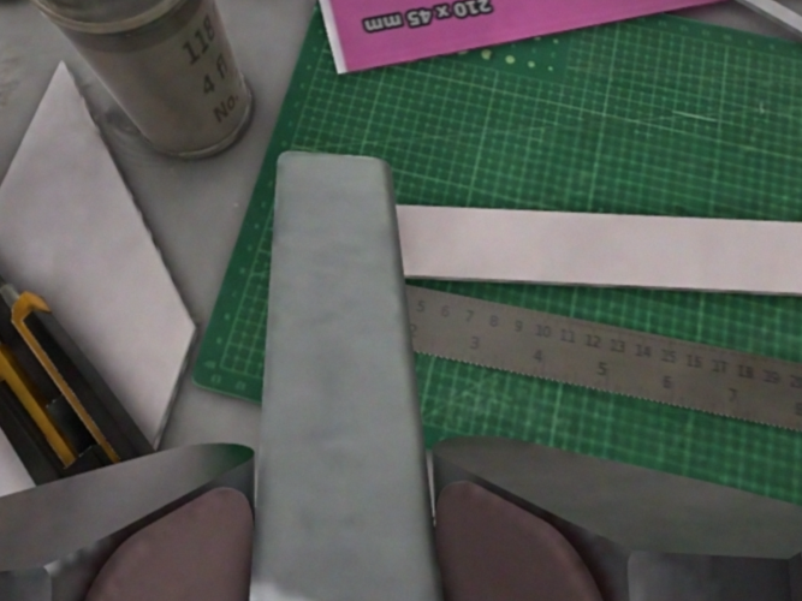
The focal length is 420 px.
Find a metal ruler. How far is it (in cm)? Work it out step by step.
Position in the image: (487, 327)
Edge pixels: (677, 406), (690, 341)
Size in the image = sqrt((690 - 677)^2 + (406 - 341)^2) = 66 px
Real size: about 2.7 cm
Distance = focal length * real size / size in the image = 420 * 2.7 / 66 = 17.2 cm
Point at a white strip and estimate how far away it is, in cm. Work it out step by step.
Position in the image: (771, 260)
Edge pixels: (627, 288), (630, 215)
Size in the image = sqrt((630 - 627)^2 + (288 - 215)^2) = 73 px
Real size: about 3.1 cm
Distance = focal length * real size / size in the image = 420 * 3.1 / 73 = 17.8 cm
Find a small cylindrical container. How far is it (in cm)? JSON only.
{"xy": [201, 106], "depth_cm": 16.3}
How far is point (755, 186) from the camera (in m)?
0.184
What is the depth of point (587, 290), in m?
0.174
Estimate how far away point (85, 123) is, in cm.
18.9
